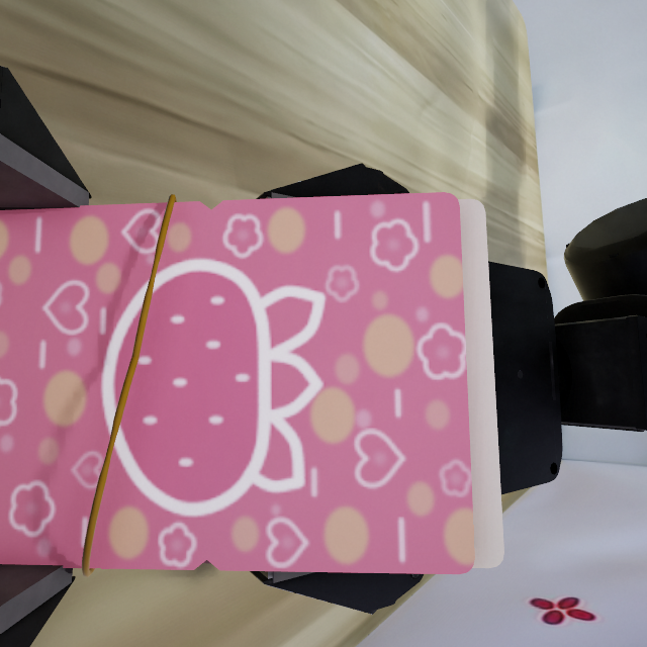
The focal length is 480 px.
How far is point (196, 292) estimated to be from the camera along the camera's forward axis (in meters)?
0.13

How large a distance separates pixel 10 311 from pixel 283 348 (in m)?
0.08

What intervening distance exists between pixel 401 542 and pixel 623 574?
0.888ft

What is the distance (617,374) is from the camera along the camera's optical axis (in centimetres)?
17.8

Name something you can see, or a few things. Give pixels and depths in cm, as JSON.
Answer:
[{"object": "thin brown-orange cord", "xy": [91, 528], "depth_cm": 11.1}]

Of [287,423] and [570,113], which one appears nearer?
[287,423]

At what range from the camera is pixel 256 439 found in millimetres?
125

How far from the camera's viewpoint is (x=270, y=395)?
0.13 metres

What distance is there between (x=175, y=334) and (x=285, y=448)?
0.141 ft

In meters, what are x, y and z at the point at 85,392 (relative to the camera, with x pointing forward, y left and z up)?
(0.130, 0.065, -0.019)

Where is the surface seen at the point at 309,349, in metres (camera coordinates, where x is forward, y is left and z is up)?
(0.127, 0.004, -0.007)

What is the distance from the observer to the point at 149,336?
0.13m

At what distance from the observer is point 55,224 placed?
136 millimetres

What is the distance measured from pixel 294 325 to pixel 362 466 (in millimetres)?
41

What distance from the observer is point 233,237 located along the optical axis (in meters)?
0.13

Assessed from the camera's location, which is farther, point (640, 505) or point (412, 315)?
point (640, 505)

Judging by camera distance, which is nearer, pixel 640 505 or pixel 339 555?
pixel 339 555

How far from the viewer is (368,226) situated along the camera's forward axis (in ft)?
0.42
